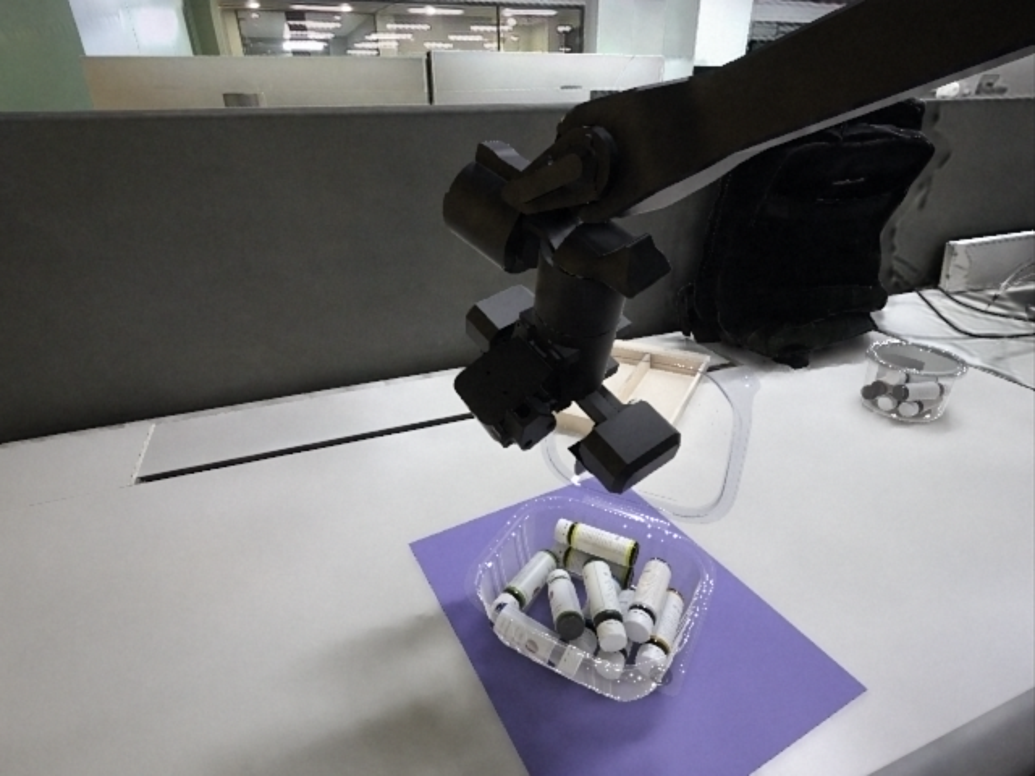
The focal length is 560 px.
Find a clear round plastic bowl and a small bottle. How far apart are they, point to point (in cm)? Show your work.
Clear round plastic bowl: at (888, 388), depth ≈ 78.7 cm
Small bottle: at (646, 592), depth ≈ 46.2 cm
Difference across the image ≈ 44.6 cm
Depth difference = 78.7 − 46.2 = 32.5 cm
Total distance = √(difference across the image² + depth difference²) = √(44.6² + 32.5²) = 55.2 cm
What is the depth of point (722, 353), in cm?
101.1
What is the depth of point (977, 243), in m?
1.249
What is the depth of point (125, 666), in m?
0.457
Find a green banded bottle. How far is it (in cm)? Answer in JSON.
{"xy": [565, 624], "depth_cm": 44.2}
